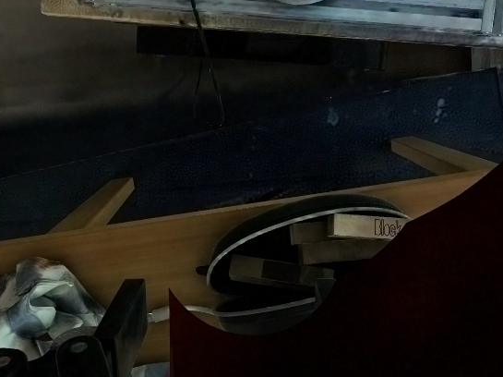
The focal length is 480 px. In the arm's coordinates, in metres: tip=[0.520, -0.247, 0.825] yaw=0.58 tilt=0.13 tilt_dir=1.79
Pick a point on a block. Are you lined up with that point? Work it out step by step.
Block: at (355, 230)
Where the gripper would land: (235, 136)
Gap right in the picture ≈ 0.083 m
Gap up in the picture ≈ -0.016 m
Picture right, in the arm's axes = (cos(yaw), sin(yaw)) = (cos(0.58), sin(0.58)) = (0.836, 0.548)
Picture up, in the arm's axes = (-sin(yaw), cos(yaw)) = (-0.548, 0.836)
Move = gap right · picture right + gap up · picture up = 0.083 · (0.836, 0.548) + (-0.016) · (-0.548, 0.836) = (0.078, 0.032) m
New position = tip + move = (0.520, -0.247) + (0.078, 0.032) = (0.598, -0.215) m
Distance to move = √(0.078² + 0.032²) = 0.084 m
Lined up (within 0.02 m)? 0.084 ≥ 0.02, so no
